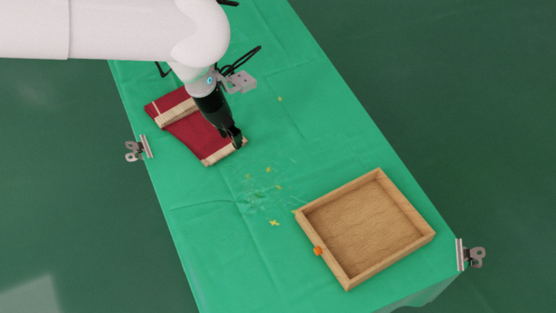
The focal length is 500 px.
Which is nearer to us in this shot, the silver bulldog clip at pixel (462,256) or the spot at pixel (71,267)?
A. the spot at pixel (71,267) B. the silver bulldog clip at pixel (462,256)
B
Which is nearer to us in this shot, the box at pixel (385,218) or the spot at pixel (378,55)?
A. the spot at pixel (378,55) B. the box at pixel (385,218)
B
Which is nearer to us in this shot, the spot at pixel (504,218) or the spot at pixel (156,187)?
A. the spot at pixel (156,187) B. the spot at pixel (504,218)
A
Which is nearer to us in this shot, the spot at pixel (166,120) or the spot at pixel (322,42)?
A. the spot at pixel (322,42) B. the spot at pixel (166,120)
B
Compute the norm of the vector from the spot at pixel (71,267) to the spot at pixel (423,276).
A. 4 ft B. 8 ft C. 2 ft D. 15 ft
A
What distance separates the spot at pixel (423,276) from the camera?
A. 6 ft B. 2 ft C. 4 ft D. 1 ft
C
